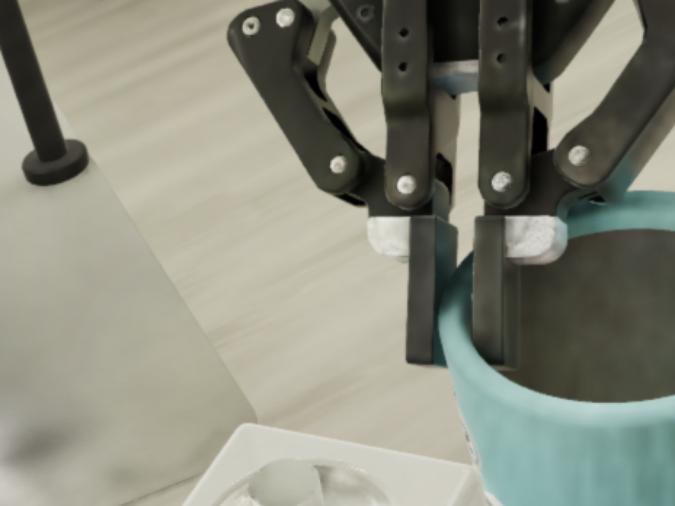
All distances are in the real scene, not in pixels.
Measured point to point, point column 114, row 429 and point column 329, row 240 are 60.4 inches apart.
Point column 409, row 377 has a depth from the camera of 73.0 inches.
Point column 329, row 240 has a depth from the camera of 86.7 inches.
From the lens, point column 425, row 160 is about 12.6 inches away.
Point column 281, row 403 sits 72.9 inches from the camera.
A straight line from point column 281, row 403 to point column 610, row 480 would be 62.1 inches long.
Point column 575, row 260 appears at a camera distance of 13.8 inches.
Point column 575, row 260 and point column 425, row 160 are 2.2 inches apart.
